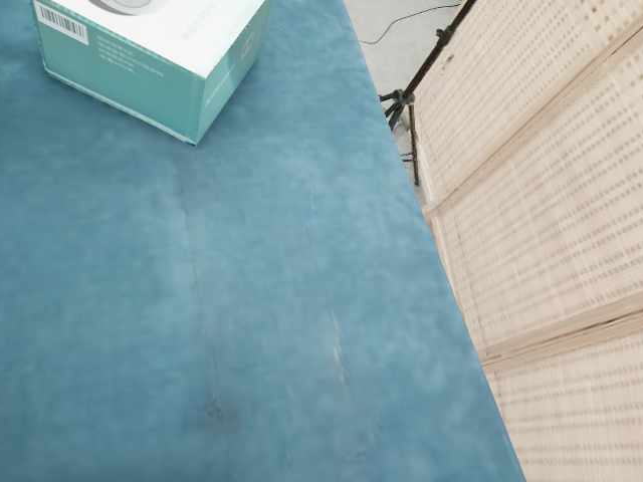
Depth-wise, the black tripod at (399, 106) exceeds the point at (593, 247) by 0.345m.
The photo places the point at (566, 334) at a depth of 1.024m.
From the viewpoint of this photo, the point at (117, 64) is 0.392m away.
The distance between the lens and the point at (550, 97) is 1.113m.
